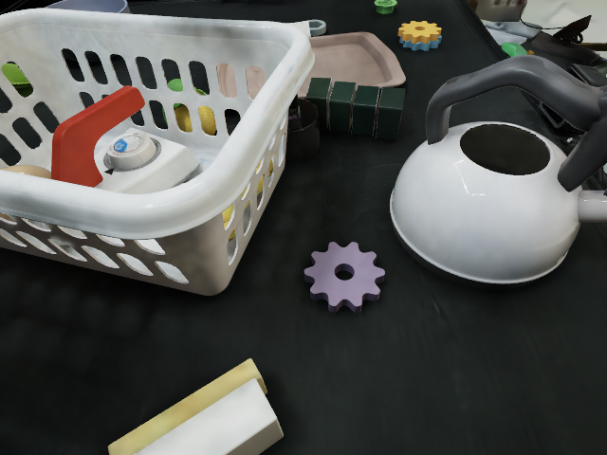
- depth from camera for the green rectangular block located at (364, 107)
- The camera is separated from the green rectangular block located at (364, 107) by 33.4 cm.
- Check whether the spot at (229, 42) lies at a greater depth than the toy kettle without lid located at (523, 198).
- yes
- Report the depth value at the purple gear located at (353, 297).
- The purple gear located at (353, 297) is at a depth of 23.4 cm.
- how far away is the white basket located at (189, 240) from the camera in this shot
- Relative to the camera, the white basket located at (189, 240) sits at a depth of 18.6 cm.
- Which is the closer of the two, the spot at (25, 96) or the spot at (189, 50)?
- Looking at the spot at (25, 96) and the spot at (189, 50), what sits nearer the lens is the spot at (189, 50).
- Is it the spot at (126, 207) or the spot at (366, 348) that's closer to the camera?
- Between the spot at (126, 207) and the spot at (366, 348), the one that comes first in depth is the spot at (126, 207).
